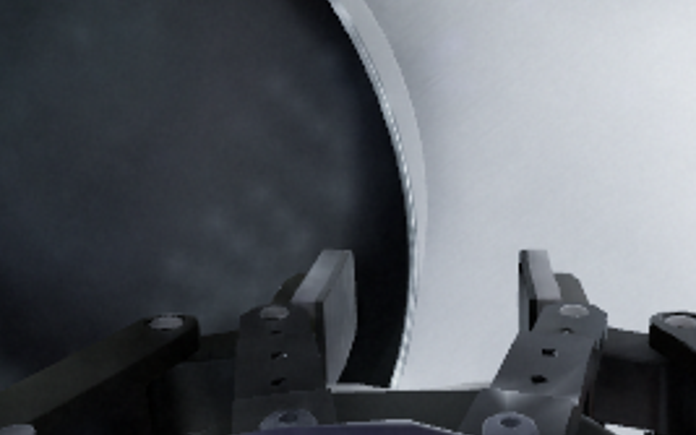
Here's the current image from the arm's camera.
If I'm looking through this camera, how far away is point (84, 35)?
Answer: About 0.310 meters
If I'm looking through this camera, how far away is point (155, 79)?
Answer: About 0.311 meters
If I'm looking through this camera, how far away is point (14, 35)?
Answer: About 0.314 meters
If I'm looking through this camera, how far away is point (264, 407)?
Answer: About 0.100 meters
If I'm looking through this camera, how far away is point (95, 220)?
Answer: About 0.328 meters
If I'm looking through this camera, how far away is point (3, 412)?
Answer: About 0.119 meters
